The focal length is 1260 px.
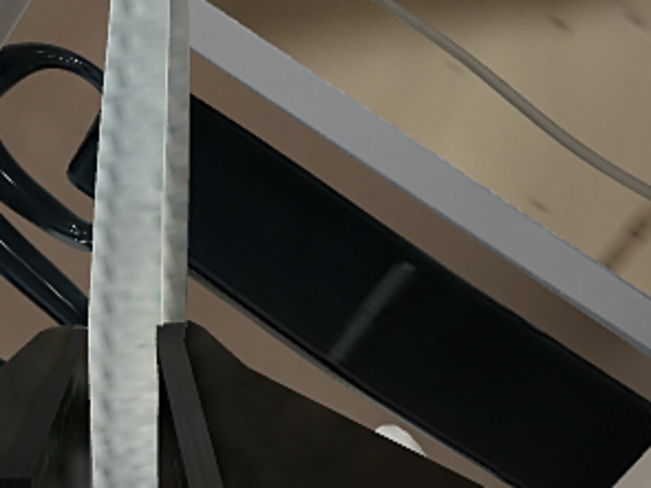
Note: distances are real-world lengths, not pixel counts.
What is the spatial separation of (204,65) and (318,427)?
192mm

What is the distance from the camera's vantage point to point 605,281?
10.93 inches

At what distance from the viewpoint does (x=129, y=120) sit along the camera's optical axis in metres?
0.146

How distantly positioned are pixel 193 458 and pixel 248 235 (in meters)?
0.187

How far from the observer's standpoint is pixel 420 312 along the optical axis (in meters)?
0.297

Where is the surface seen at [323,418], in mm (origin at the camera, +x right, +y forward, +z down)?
(0, 118, 16)

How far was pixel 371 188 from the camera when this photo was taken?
309 millimetres

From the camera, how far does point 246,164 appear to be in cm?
28.6

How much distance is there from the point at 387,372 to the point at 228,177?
59 mm

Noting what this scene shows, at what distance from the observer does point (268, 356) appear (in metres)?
0.321

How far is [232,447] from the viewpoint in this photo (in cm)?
10.9

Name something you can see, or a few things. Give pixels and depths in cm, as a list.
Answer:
- long black case [413, 308]: 29.6 cm
- long thin grey strip [124, 433]: 16.0 cm

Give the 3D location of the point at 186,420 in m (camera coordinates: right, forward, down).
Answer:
(-0.013, 0.115, 0.016)

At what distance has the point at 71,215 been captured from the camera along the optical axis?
0.283 meters
